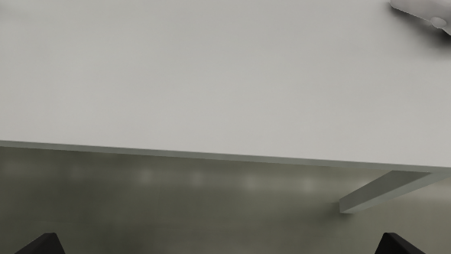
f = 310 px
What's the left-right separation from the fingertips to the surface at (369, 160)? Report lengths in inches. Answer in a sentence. The left/right displacement of the surface at (369, 160) relative to the tool tip is 7.4 in to the right.
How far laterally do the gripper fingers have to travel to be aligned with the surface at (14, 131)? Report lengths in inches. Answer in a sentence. The arm's lateral step to align the jaws with the surface at (14, 131) is 10.6 in to the left.
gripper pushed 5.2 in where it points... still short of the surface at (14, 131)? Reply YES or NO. YES
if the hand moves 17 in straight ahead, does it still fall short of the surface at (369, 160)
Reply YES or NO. NO
